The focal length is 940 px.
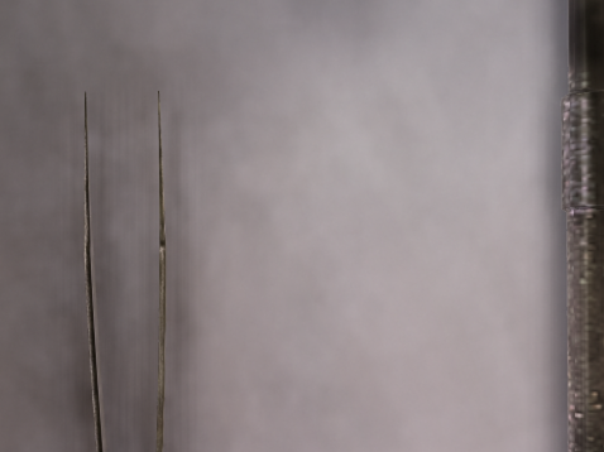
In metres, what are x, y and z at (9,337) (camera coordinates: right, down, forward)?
(-0.059, 0.022, 0.187)

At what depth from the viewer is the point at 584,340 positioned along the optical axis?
0.630 feet

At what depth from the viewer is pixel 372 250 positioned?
0.198 meters

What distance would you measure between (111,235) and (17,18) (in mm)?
48

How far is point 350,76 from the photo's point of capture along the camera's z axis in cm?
20.0

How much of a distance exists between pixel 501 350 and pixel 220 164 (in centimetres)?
7.1

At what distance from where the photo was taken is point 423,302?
0.650ft

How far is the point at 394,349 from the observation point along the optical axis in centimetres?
19.6

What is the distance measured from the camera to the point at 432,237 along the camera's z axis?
0.200 m

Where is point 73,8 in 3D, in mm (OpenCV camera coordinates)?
(-47, -45, 194)

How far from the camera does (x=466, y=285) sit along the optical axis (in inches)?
7.86

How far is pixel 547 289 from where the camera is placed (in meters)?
0.202

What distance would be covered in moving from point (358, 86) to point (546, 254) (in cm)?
5.4

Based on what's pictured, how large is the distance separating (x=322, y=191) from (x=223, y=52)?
0.036m
